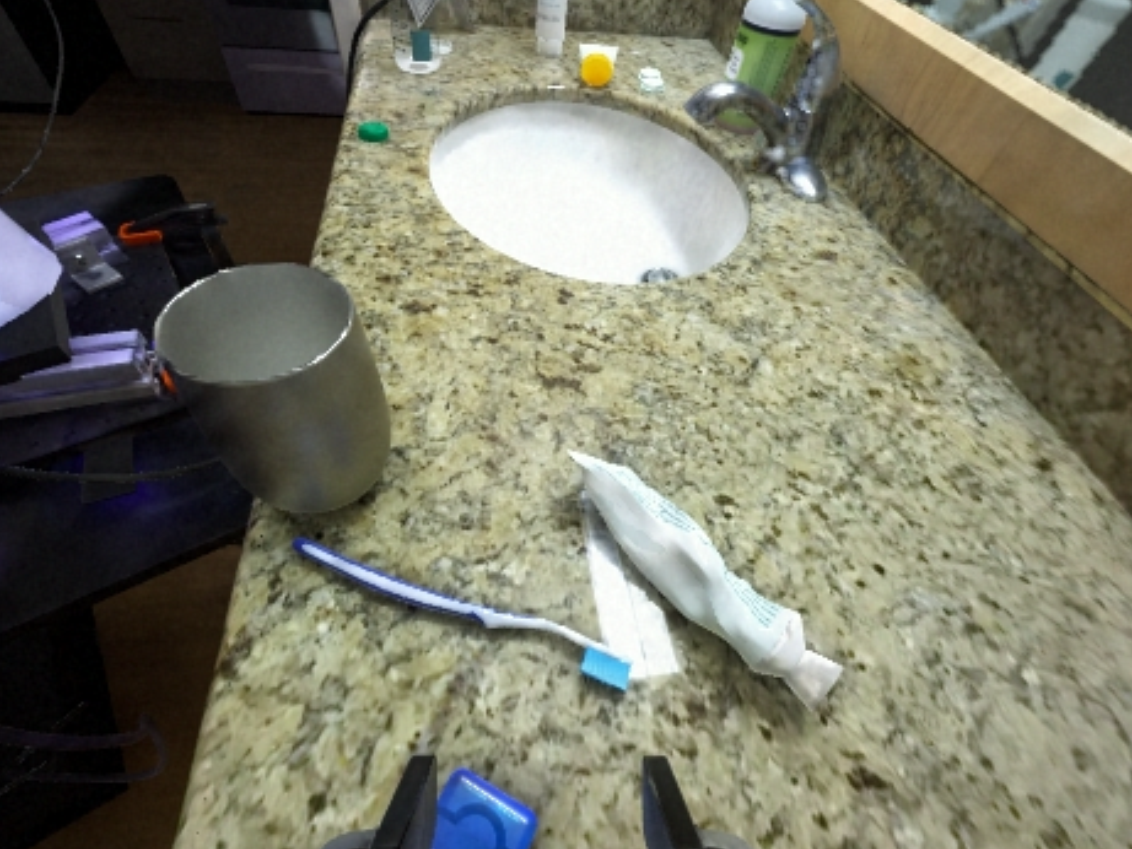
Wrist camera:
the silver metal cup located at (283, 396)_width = 8.0 cm
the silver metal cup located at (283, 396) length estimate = 12.4 cm
